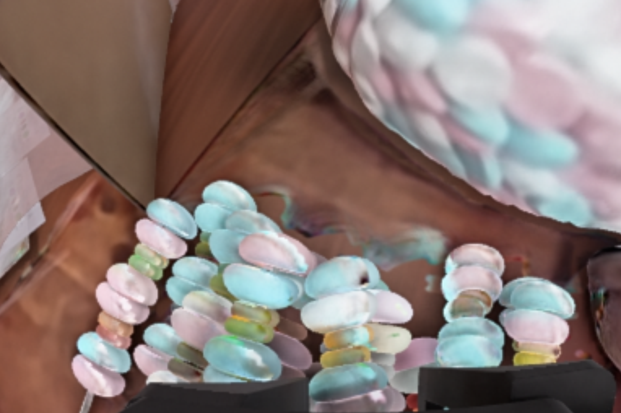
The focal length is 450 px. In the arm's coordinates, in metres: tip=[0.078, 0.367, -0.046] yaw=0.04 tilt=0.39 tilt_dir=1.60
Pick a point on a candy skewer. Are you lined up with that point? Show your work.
Candy skewer: pixel (337, 278)
Spot straight below the gripper: (362, 389)
Gap right in the picture ≈ -0.009 m
Gap up in the picture ≈ 0.036 m
Picture right, in the arm's axes = (cos(yaw), sin(yaw)) = (cos(0.04), sin(0.04)) = (0.999, 0.040)
Picture up, in the arm's axes = (-sin(yaw), cos(yaw)) = (-0.040, 0.999)
Move = gap right × picture right + gap up × picture up = -0.009 × (0.999, 0.040) + 0.036 × (-0.040, 0.999) = (-0.010, 0.036) m
Goal = tip + move = (0.078, 0.367) + (-0.010, 0.036) = (0.068, 0.403) m
Length of the move = √((-0.010)² + 0.036²) = 0.037 m
Lined up (within 0.02 m)? 0.037 ≥ 0.02, so no
